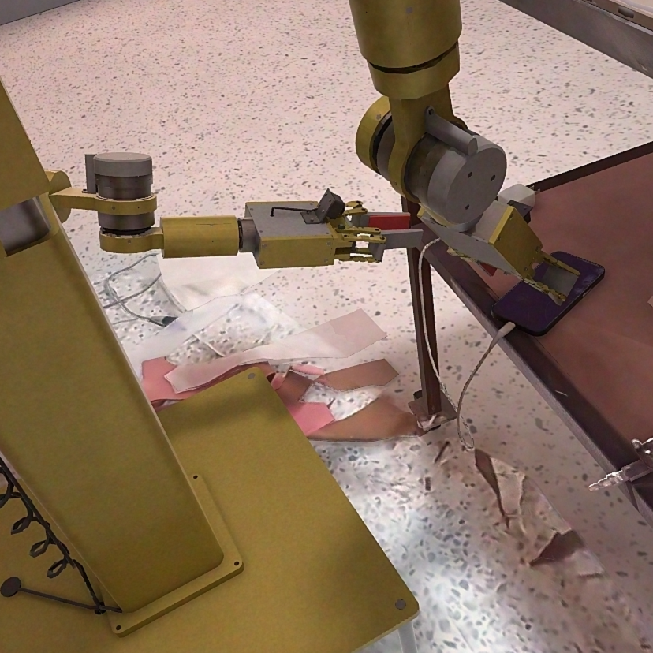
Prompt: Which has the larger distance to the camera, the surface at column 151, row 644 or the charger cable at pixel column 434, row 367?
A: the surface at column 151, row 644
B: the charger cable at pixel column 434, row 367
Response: B

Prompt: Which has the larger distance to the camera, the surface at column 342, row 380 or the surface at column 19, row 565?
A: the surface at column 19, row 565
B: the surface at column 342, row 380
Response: B

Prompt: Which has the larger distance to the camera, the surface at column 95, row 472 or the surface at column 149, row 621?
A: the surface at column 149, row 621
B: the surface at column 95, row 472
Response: A

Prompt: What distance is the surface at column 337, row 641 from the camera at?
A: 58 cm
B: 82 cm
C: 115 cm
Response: B

